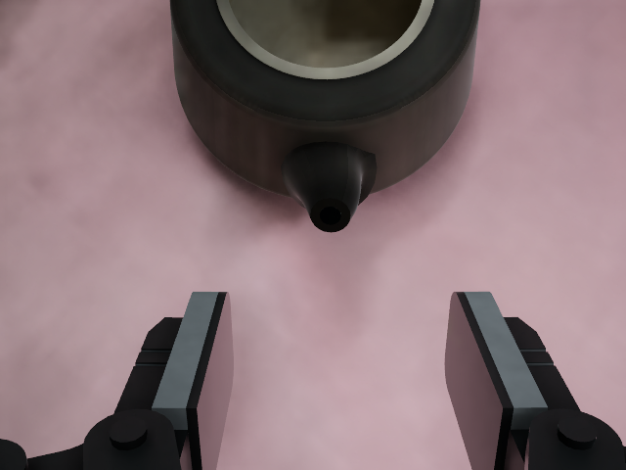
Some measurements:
point (246, 50) along-axis offset from the jaw tips: 73 mm
side shift to align with point (277, 83): left: 15 mm
point (277, 83) distance along gripper axis: 67 mm
point (246, 50) in-plane gripper correction: left: 23 mm, up: 43 mm
